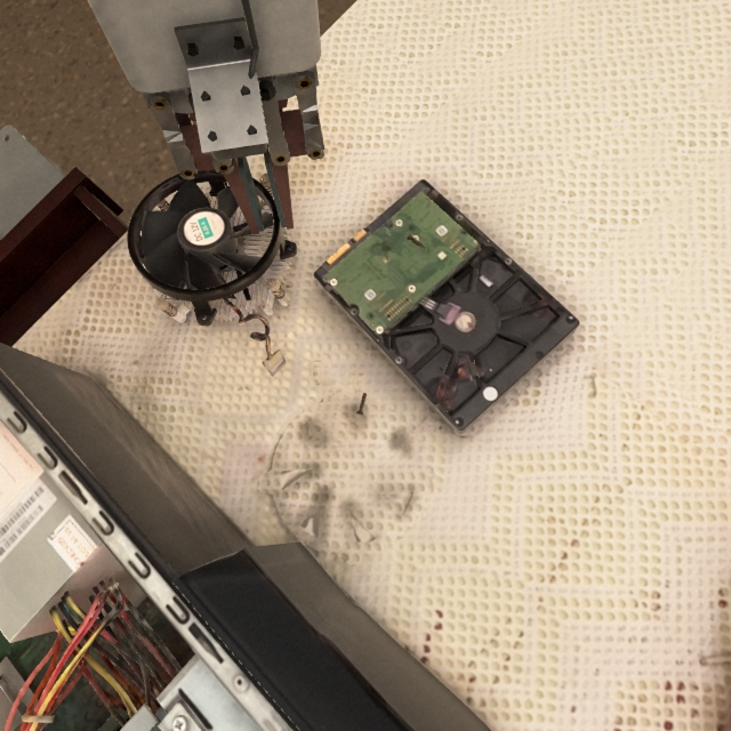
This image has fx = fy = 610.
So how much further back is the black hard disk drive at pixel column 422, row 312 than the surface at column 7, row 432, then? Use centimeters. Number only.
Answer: 10
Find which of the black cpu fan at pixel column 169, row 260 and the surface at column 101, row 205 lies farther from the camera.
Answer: surface at column 101, row 205
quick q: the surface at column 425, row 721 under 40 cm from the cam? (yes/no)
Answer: yes
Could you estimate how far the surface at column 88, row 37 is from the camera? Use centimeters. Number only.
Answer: 154
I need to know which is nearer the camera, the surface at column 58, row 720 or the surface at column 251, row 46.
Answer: surface at column 251, row 46
